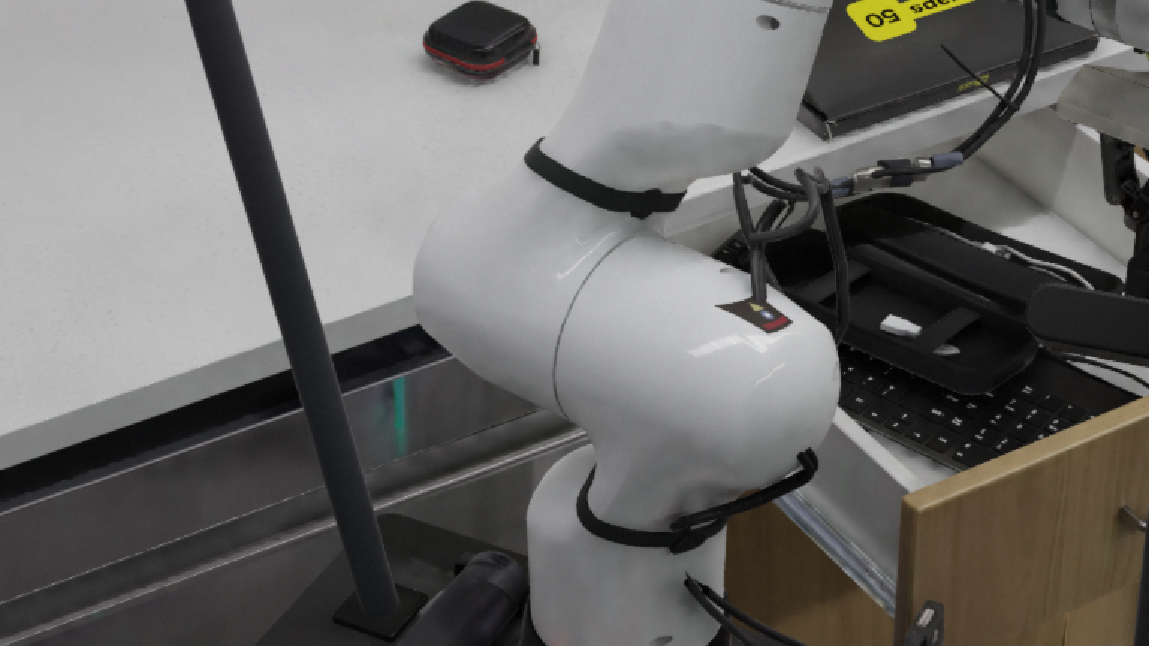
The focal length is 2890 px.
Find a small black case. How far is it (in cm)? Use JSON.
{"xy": [495, 35], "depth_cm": 221.2}
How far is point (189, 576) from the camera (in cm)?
201.0
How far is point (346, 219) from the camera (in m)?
2.068
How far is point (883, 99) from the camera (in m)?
2.140
